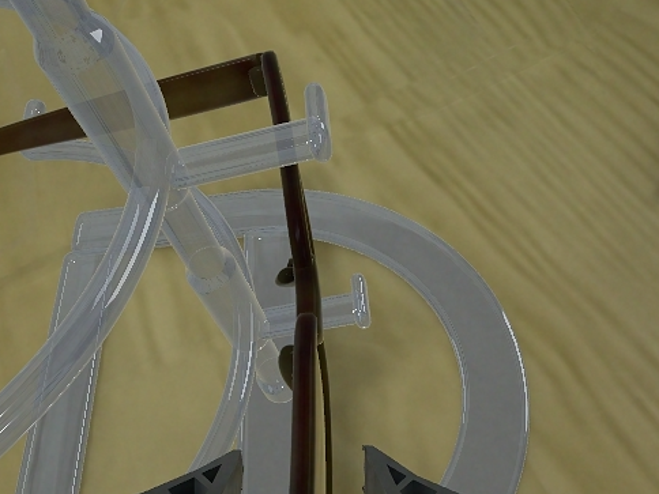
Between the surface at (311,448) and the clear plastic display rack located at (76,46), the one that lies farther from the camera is the surface at (311,448).
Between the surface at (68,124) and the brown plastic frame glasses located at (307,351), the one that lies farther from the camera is the surface at (68,124).
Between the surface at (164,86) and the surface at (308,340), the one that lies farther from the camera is the surface at (164,86).
